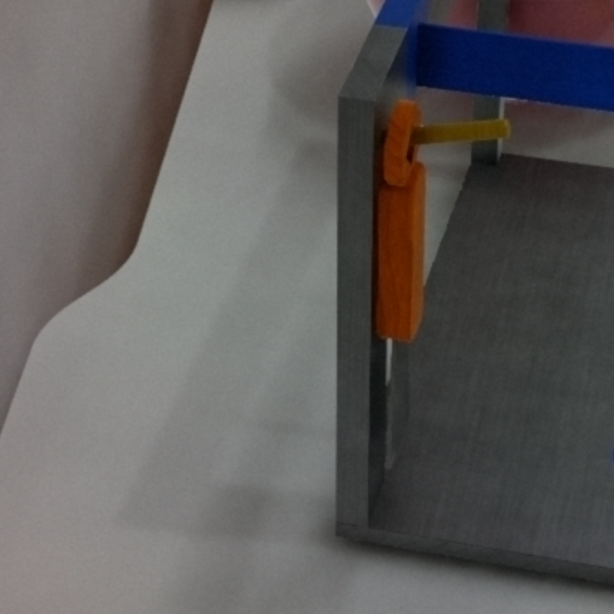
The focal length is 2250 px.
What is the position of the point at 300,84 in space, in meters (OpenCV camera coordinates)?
(-0.003, -0.089, 0.898)

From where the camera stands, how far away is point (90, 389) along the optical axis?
2.427 ft

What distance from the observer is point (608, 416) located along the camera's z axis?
0.714 meters

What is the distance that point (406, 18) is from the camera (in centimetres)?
62.0

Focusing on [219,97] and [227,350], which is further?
[219,97]

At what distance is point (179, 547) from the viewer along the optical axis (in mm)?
678

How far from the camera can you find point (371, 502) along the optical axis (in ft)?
2.207

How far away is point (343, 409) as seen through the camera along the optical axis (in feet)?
2.126

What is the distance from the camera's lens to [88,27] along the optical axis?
82.5 centimetres

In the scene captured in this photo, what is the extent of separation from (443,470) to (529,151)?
7.94 inches

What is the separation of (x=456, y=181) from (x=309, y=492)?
18.5 cm

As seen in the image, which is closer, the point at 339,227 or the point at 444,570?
the point at 339,227

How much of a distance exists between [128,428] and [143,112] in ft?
0.847

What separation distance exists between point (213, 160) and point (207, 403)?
5.78 inches

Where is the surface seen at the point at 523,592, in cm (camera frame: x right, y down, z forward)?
(6.4, 8.4, 66.2)

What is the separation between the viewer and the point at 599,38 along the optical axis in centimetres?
82.1

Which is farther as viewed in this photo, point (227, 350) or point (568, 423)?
point (227, 350)
